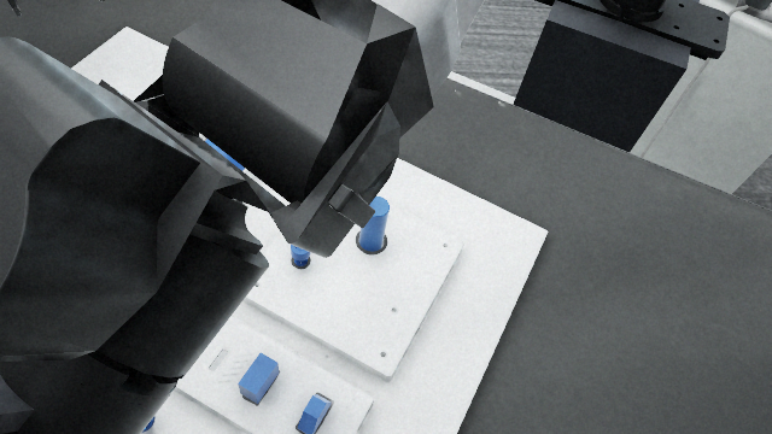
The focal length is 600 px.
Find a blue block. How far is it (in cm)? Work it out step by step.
Pixel: (253, 389)
Edges: (246, 396), (271, 359)
Size in the image = sqrt((271 - 246)^2 + (396 - 359)^2) = 45 px
Physical size ≈ 2.4 cm
Depth = focal length * physical size / size in the image = 600 * 2.4 / 45 = 32.0 cm
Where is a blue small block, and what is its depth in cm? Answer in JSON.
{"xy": [311, 418], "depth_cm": 32.3}
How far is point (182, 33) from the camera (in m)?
0.20
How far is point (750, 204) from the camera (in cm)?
48.4
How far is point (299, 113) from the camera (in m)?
0.18
